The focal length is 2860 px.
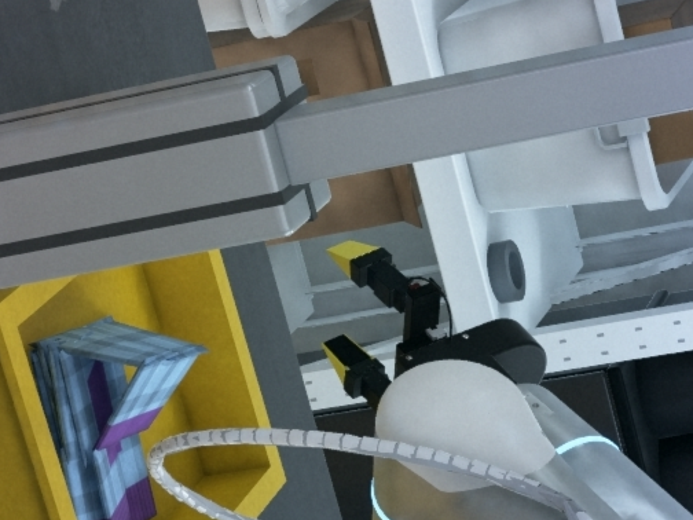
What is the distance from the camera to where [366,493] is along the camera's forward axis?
12.617ft

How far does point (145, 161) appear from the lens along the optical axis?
1.248 meters

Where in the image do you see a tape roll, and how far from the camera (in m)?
[512, 266], 3.689 m

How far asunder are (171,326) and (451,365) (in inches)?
19.59

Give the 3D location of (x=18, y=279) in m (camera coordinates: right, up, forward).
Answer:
(-0.147, -0.009, 1.284)

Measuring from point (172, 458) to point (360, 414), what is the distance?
1561mm

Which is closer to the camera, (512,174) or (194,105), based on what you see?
(194,105)

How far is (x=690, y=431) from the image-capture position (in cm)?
377.4

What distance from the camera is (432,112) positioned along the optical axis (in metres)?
1.212

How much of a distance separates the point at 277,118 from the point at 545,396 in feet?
2.515

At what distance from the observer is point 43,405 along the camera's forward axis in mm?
2064

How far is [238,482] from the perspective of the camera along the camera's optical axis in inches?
89.50

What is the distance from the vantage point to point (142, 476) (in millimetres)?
2193

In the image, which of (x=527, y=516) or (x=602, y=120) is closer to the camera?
(x=602, y=120)

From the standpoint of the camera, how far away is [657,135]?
3.569 meters

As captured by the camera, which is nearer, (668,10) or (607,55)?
(607,55)

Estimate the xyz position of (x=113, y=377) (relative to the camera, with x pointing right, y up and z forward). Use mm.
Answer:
(-177, -89, 2175)

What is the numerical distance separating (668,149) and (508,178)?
0.676 ft
